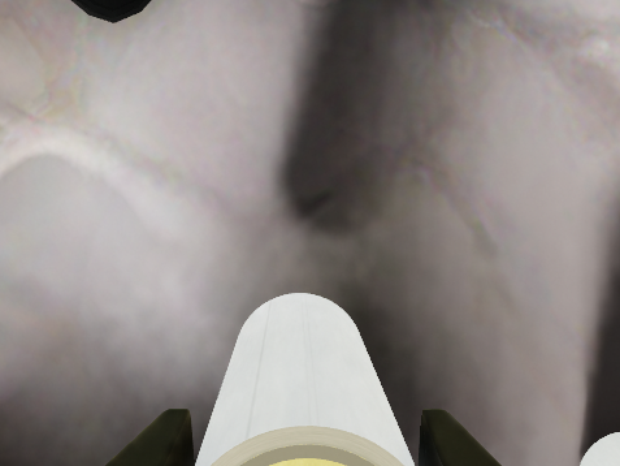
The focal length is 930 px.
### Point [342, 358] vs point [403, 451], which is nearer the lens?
Point [403, 451]

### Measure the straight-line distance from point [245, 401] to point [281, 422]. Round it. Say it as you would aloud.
Two centimetres

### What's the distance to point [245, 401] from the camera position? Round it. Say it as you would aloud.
Twelve centimetres

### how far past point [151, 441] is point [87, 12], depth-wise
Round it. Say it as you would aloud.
Fifteen centimetres

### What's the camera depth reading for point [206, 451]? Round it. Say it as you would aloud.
Eleven centimetres

